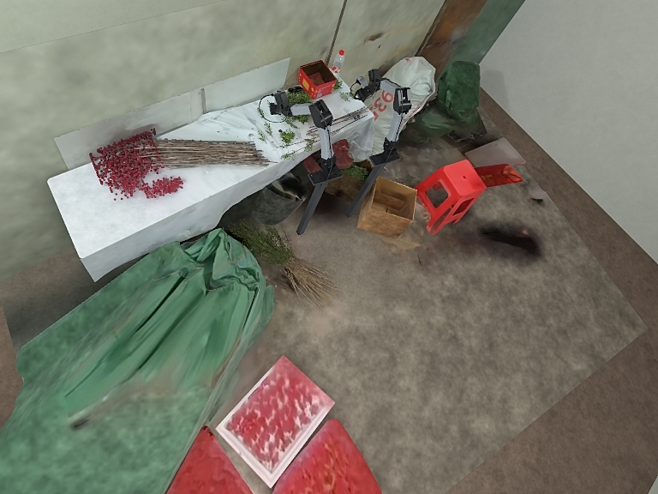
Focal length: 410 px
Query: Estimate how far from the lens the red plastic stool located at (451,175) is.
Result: The depth at the red plastic stool located at (451,175) is 3.20 m.
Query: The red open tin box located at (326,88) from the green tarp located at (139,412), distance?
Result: A straight line from the red open tin box located at (326,88) to the green tarp located at (139,412) would be 2.20 m long.
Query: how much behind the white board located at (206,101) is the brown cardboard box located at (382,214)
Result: The depth of the brown cardboard box located at (382,214) minus the depth of the white board located at (206,101) comes out to 0.74 m.
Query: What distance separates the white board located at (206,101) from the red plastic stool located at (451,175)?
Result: The real-world distance between the white board located at (206,101) and the red plastic stool located at (451,175) is approximately 1.89 m.
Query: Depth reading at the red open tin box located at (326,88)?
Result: The estimated depth of the red open tin box located at (326,88) from the camera is 2.72 m.
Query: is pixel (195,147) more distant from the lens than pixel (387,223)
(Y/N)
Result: N
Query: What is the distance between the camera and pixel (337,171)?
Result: The distance between the lens and pixel (337,171) is 2.50 m.
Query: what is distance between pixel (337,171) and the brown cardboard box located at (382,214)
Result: The estimated distance from the brown cardboard box located at (382,214) to pixel (337,171) is 0.72 m.
